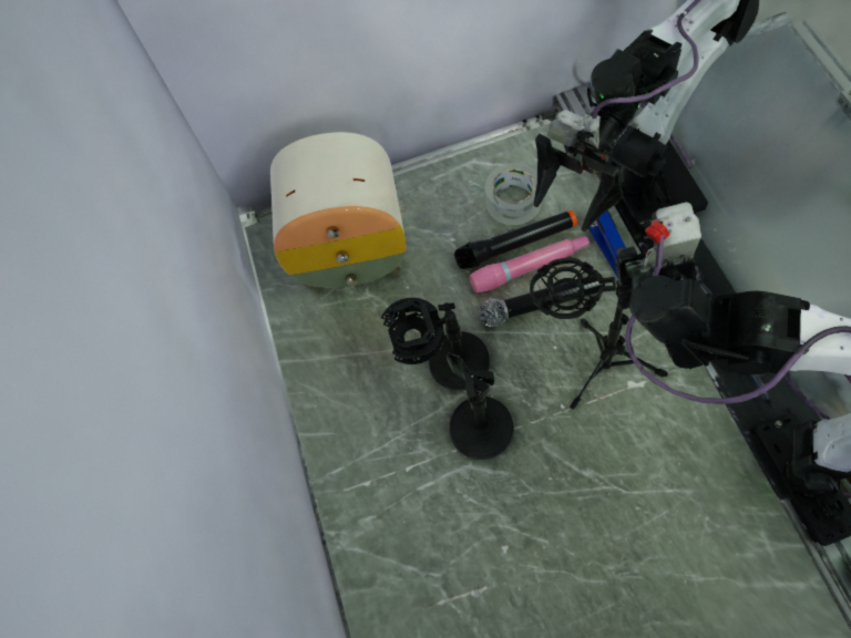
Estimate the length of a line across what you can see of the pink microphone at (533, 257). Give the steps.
Actual size ≈ 24.0 cm
Edges: (471, 285), (585, 235)
Size in pixels = √((585 - 471)² + (285 - 235)²) = 124 px
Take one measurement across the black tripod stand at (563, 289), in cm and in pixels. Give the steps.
Actual size ≈ 10.1 cm
Edges: (535, 304), (598, 271)
Size in pixels = √((598 - 535)² + (304 - 271)²) = 71 px
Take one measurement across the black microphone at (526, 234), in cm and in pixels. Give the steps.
Actual size ≈ 18.3 cm
Edges: (487, 249), (576, 216)
Size in pixels = √((576 - 487)² + (249 - 216)²) = 95 px
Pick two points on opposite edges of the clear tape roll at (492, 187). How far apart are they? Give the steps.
Actual size ≈ 12.2 cm
Edges: (508, 163), (516, 224)
Size in pixels = √((516 - 508)² + (224 - 163)²) = 62 px
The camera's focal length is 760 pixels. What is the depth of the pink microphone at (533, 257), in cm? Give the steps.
Distance from the camera = focal length · actual size / size in pixels = 760 · 24.0 / 124 = 147.1 cm
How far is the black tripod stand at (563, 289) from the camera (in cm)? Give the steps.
Distance from the camera = focal length · actual size / size in pixels = 760 · 10.1 / 71 = 108.1 cm
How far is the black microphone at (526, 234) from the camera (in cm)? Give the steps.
Distance from the camera = focal length · actual size / size in pixels = 760 · 18.3 / 95 = 146.4 cm
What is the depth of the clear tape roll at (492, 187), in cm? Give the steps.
Distance from the camera = focal length · actual size / size in pixels = 760 · 12.2 / 62 = 149.5 cm
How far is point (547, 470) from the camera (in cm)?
126.4
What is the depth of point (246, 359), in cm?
117.8
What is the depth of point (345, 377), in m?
1.38
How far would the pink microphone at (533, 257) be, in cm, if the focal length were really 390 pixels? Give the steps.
Distance from the camera = focal length · actual size / size in pixels = 390 · 24.0 / 124 = 75.5 cm
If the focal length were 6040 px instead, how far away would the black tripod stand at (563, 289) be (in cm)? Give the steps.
Distance from the camera = focal length · actual size / size in pixels = 6040 · 10.1 / 71 = 859.2 cm
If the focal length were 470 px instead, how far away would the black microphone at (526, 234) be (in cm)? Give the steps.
Distance from the camera = focal length · actual size / size in pixels = 470 · 18.3 / 95 = 90.5 cm
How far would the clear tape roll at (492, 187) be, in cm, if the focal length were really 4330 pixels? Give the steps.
Distance from the camera = focal length · actual size / size in pixels = 4330 · 12.2 / 62 = 852.0 cm
